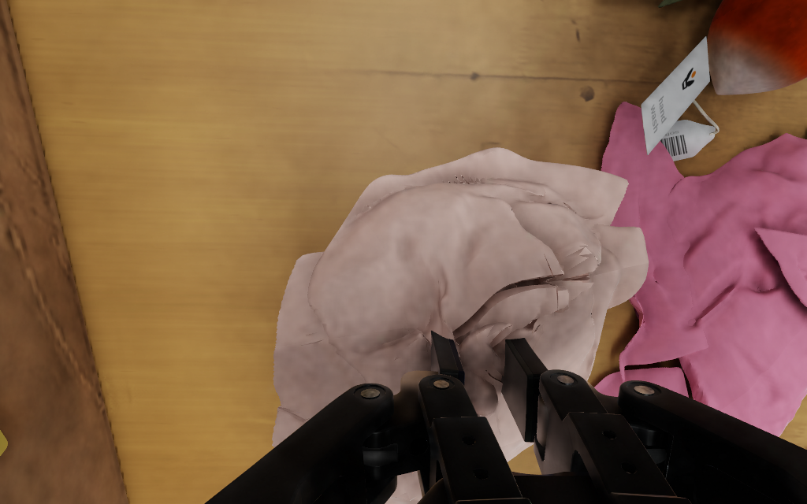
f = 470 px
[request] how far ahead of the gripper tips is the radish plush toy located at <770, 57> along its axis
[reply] Around 9.5 centimetres
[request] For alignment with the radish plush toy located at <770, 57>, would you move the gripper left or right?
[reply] Right
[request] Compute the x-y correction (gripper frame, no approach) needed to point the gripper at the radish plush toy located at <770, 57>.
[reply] Right: 16.5 centimetres; up: 11.6 centimetres
